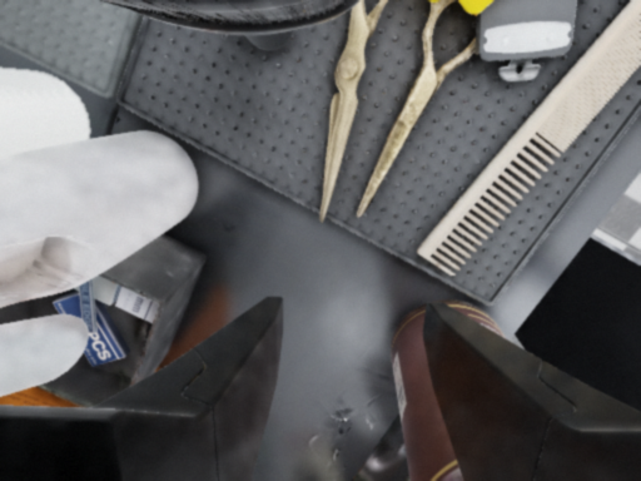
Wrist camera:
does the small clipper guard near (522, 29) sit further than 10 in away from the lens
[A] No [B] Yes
[A] No
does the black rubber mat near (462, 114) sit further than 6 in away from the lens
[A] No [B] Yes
[B] Yes
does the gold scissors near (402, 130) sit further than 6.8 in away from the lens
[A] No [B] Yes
[B] Yes
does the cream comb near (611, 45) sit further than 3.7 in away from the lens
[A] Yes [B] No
[A] Yes
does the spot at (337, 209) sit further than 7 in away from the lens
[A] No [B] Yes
[B] Yes
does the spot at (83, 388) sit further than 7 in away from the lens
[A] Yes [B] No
[A] Yes
